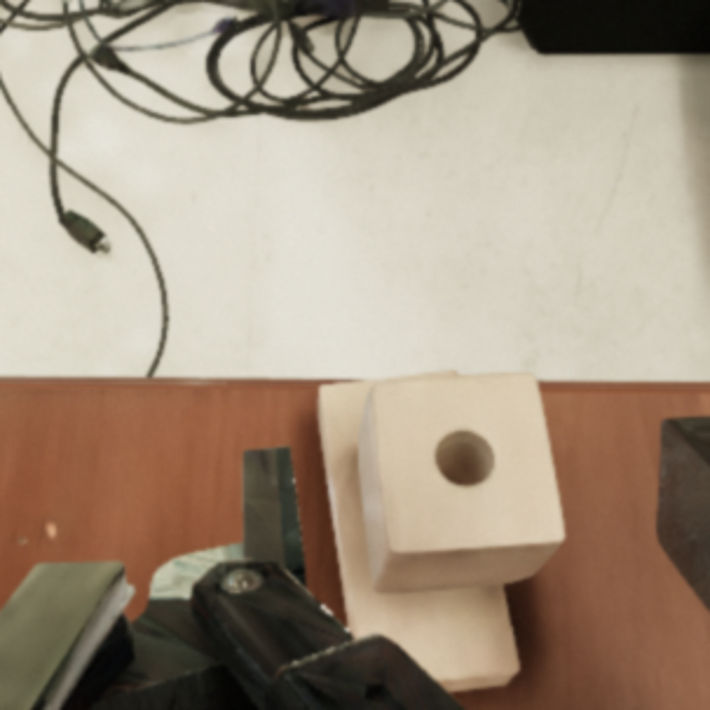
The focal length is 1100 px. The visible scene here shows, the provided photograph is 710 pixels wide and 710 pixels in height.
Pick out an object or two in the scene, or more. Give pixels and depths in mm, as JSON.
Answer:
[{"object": "wooden cube", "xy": [446, 523], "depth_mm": 176}]

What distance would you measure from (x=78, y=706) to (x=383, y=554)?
83 millimetres

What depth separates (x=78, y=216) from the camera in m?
1.114

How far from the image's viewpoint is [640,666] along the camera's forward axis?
21.1 cm

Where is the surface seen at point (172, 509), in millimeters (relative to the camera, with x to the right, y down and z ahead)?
(-38, 32, 221)

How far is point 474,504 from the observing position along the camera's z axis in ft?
0.584

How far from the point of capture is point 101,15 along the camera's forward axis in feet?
4.101

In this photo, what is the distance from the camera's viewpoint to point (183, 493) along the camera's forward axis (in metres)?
0.223

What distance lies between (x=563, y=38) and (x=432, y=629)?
1113mm

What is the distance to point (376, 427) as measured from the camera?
0.183 m

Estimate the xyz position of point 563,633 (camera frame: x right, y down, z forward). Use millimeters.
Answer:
(40, 54, 213)

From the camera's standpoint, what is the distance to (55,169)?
3.774ft

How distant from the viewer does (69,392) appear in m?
0.232
